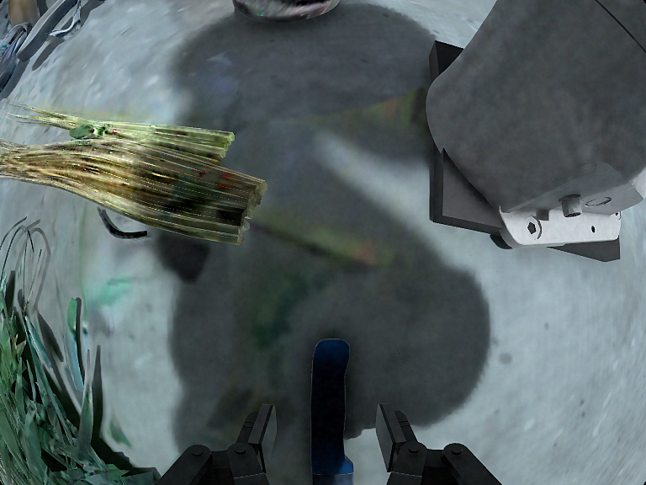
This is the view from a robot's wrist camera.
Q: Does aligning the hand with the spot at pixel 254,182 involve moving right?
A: No.
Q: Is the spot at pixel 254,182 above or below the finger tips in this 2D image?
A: Above.
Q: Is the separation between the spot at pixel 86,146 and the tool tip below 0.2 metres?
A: No.
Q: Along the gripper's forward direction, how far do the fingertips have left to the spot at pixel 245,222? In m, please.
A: Approx. 0.032 metres.
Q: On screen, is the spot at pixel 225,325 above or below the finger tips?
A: Above.
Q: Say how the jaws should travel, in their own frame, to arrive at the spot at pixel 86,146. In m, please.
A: Left by 0.222 metres, up by 0.189 metres, forward by 0.051 metres.
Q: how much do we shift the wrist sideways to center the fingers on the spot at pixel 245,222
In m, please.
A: Left by 0.049 metres.
